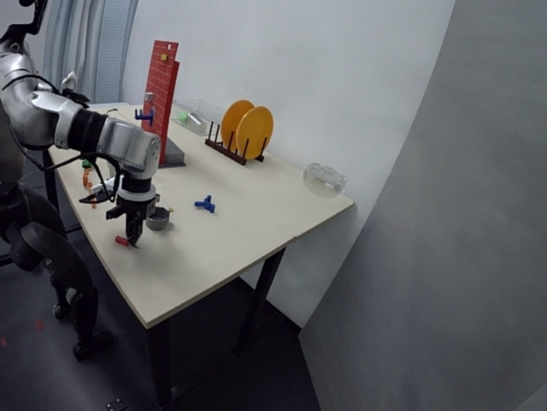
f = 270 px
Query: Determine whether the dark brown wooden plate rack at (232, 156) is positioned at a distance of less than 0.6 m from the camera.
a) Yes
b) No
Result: b
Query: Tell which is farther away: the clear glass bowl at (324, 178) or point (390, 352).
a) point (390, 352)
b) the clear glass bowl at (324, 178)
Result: b
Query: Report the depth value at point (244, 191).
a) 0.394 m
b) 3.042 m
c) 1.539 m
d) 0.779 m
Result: d
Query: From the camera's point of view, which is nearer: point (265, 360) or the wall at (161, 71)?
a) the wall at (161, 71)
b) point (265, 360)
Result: a
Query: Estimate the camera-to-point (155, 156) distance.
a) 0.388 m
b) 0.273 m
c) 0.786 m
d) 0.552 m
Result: a
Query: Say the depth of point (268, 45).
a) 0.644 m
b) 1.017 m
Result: b
